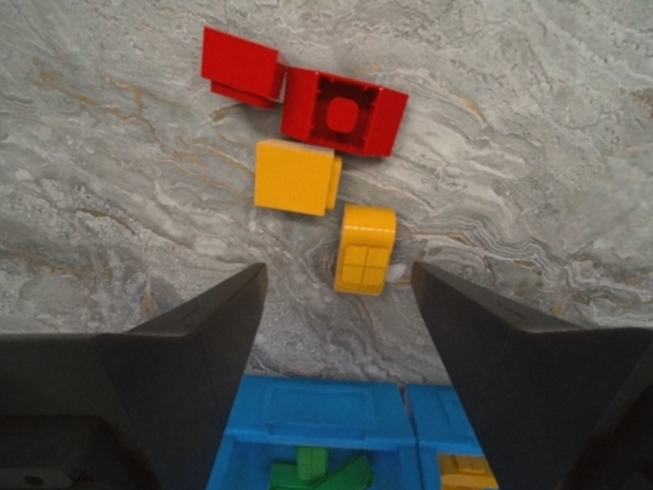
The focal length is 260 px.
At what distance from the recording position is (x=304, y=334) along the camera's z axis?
0.225 metres

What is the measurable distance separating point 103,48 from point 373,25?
144 millimetres

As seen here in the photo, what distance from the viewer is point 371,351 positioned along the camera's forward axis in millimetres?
230

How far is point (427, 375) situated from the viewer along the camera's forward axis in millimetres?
241

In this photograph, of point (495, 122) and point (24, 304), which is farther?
point (24, 304)

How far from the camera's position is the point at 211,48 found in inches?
4.40

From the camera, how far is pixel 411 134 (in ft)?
0.505

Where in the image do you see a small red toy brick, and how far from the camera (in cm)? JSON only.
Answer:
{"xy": [236, 64], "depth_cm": 11.4}

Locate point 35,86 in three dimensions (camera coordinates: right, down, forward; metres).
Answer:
(-0.167, -0.091, 0.149)

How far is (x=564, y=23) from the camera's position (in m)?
0.130

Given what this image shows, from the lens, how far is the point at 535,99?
145 millimetres

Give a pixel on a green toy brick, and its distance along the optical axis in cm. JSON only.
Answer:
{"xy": [340, 484], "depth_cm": 26.0}

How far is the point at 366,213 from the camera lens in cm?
16.4

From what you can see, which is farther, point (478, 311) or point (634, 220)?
point (634, 220)

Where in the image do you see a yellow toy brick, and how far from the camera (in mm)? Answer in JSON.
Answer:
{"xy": [283, 173], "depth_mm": 133}

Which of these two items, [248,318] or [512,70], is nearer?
[248,318]

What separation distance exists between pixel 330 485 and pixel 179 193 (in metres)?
0.303

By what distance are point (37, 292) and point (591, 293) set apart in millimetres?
436

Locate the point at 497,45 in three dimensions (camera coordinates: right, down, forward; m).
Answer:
(0.087, -0.102, 0.135)

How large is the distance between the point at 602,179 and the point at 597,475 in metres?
0.185
